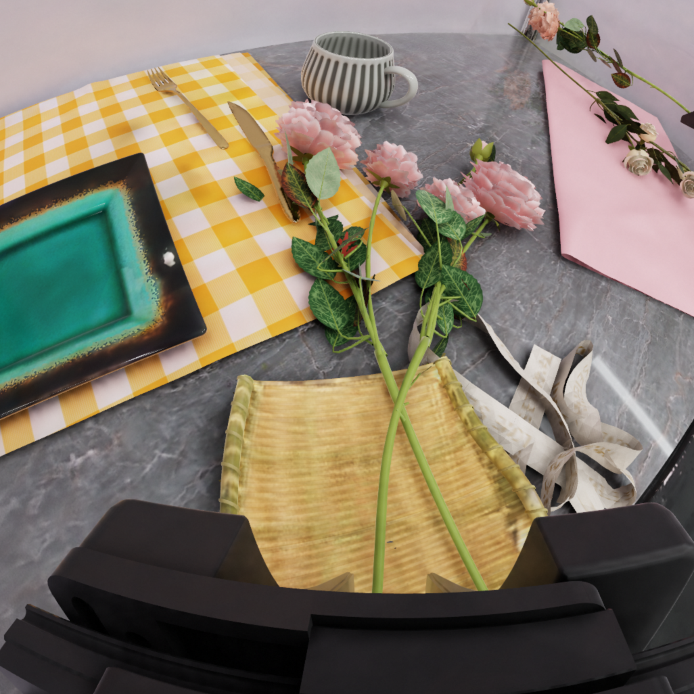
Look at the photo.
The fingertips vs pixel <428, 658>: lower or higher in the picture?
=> Higher
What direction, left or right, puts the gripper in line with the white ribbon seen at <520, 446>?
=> Right
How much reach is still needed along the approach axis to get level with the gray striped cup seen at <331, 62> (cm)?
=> About 34.6 cm
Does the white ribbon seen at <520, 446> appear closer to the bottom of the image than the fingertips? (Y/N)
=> N
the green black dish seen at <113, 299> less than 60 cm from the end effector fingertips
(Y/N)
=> Y
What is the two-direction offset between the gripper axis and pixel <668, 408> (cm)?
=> 24.1 cm right, 3.1 cm down
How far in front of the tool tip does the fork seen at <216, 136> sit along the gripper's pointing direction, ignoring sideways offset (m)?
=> About 0.310 m
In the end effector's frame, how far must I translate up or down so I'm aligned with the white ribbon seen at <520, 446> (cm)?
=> 2.2 cm down
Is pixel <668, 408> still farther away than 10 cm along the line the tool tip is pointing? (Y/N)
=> Y
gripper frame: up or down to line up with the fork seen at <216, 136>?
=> Up
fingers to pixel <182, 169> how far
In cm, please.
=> About 36.8 cm
